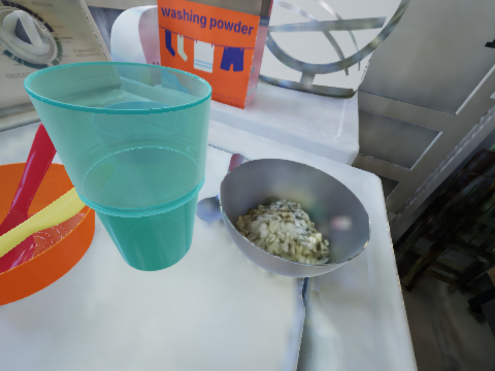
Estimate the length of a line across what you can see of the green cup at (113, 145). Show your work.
Physical size ~ 11.2 cm
Edges: (107, 230), (119, 61)
Apparent size = sqrt((119 - 107)**2 + (230 - 61)**2) = 169 px
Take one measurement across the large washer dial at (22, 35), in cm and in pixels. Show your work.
Physical size ~ 5.9 cm
Edges: (11, 48), (37, 21)
Apparent size = sqrt((37 - 11)**2 + (48 - 21)**2) = 37 px
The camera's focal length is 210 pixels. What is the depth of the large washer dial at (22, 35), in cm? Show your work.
Distance = focal length * physical size / apparent size = 210 * 5.9 / 37 = 33.5 cm
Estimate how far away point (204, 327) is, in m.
0.151
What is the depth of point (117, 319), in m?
0.148
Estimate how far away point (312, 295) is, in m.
0.179
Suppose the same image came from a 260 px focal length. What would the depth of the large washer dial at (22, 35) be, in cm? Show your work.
Distance = focal length * physical size / apparent size = 260 * 5.9 / 37 = 41.5 cm
